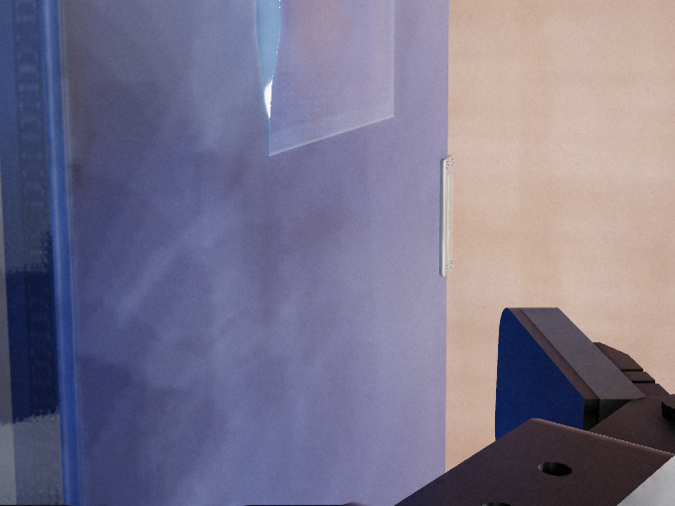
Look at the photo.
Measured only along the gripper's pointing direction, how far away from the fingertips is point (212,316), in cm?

About 2.5 centimeters.

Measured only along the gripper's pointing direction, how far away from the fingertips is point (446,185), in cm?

About 18.3 centimeters.

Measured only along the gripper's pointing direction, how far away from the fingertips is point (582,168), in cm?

About 31.1 centimeters.

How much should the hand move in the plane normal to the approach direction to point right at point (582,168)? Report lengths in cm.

In gripper coordinates, pointing the fingers straight at point (582,168) calls for a shift of 15.1 centimeters to the right and 2.4 centimeters down.

